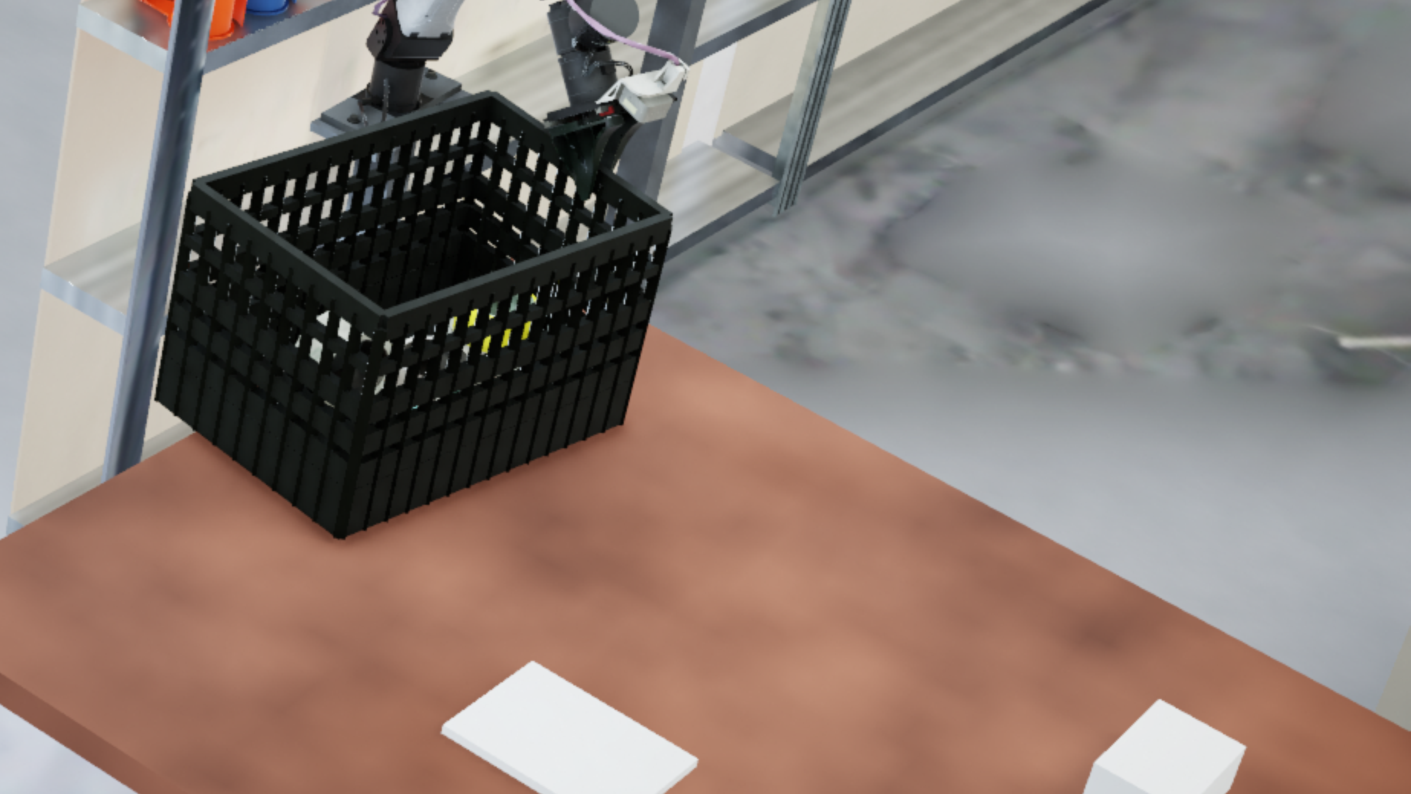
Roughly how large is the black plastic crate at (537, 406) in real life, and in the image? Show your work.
Physical span ≈ 57.0 cm
Edges: (154, 393), (669, 238)
Span in pixels = sqrt((669 - 154)^2 + (393 - 238)^2) = 538 px
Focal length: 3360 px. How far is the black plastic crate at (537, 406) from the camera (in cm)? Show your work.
Depth = focal length * physical span / span in pixels = 3360 * 57.0 / 538 = 356.0 cm
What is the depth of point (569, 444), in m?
3.667
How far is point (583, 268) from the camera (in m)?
3.509
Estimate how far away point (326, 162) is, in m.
3.574
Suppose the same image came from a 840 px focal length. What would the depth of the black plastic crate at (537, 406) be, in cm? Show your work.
Depth = focal length * physical span / span in pixels = 840 * 57.0 / 538 = 89.0 cm
